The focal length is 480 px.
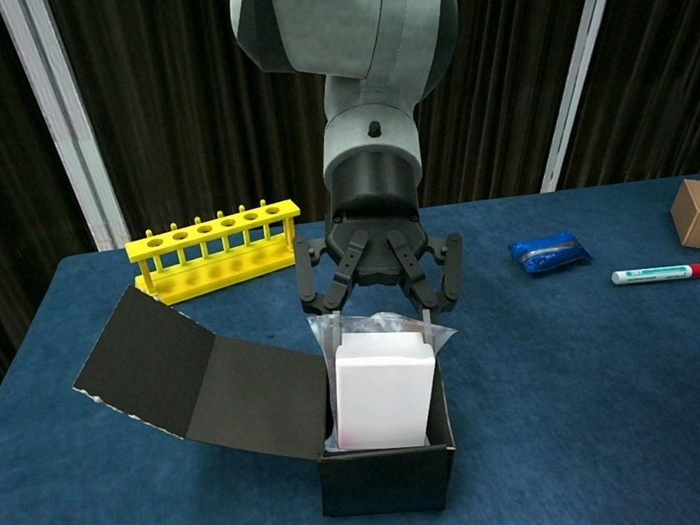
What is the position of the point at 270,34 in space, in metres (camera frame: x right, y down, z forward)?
(-0.060, -0.171, 0.359)

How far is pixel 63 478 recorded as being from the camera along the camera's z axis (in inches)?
17.38

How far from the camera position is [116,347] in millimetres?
348

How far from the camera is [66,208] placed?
839 millimetres

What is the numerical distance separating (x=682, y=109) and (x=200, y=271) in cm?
110.0

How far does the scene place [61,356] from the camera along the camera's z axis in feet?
1.86

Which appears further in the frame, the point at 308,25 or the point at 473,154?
the point at 473,154

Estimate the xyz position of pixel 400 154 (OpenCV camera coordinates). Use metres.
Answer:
(0.042, -0.091, 0.405)

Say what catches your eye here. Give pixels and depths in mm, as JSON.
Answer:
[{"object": "blue packet", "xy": [565, 248], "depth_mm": 680}, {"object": "white packet", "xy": [372, 349], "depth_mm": 331}, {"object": "yellow test tube rack", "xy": [272, 254], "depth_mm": 709}, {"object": "black cardboard box", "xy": [292, 396], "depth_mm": 399}]

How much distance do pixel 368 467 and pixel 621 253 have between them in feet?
1.83

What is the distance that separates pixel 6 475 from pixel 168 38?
1.984 feet

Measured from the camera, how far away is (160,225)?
2.871 feet

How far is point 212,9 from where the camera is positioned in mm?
720

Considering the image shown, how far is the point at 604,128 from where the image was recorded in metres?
1.15

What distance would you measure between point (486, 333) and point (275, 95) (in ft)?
1.73

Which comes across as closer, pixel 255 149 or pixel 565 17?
pixel 255 149

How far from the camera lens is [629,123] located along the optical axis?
113.2 centimetres
